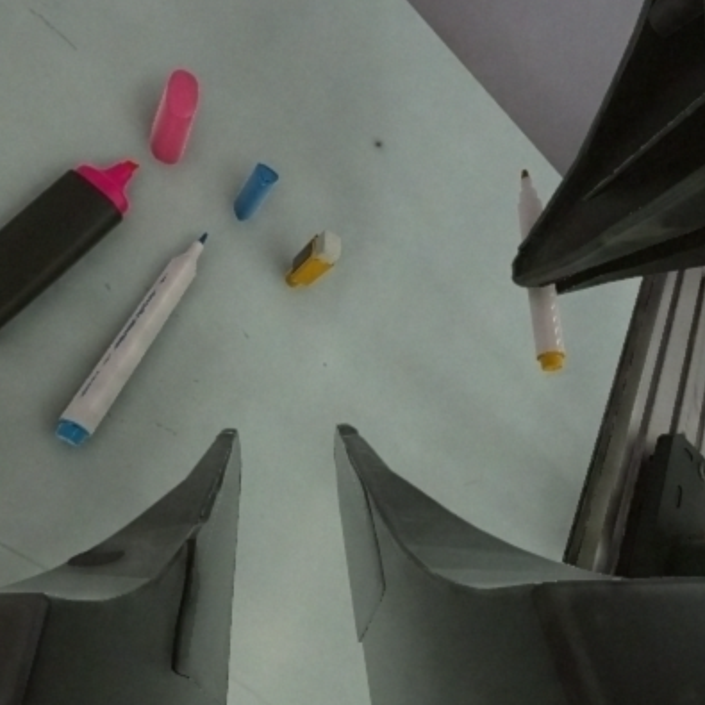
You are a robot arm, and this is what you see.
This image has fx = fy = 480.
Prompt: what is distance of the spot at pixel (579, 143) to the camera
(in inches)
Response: The spot at pixel (579, 143) sits about 18.8 inches away.

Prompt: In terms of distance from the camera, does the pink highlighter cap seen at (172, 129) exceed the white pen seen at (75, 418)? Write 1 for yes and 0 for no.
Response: 1

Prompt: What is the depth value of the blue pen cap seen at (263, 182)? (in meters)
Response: Depth: 0.222 meters.

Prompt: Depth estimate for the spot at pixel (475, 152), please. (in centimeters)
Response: The camera is 37.2 centimeters from the spot at pixel (475, 152).

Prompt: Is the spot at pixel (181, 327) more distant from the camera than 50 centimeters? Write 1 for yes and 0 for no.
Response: 0

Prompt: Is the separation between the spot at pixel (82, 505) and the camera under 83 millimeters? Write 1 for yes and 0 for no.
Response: 0

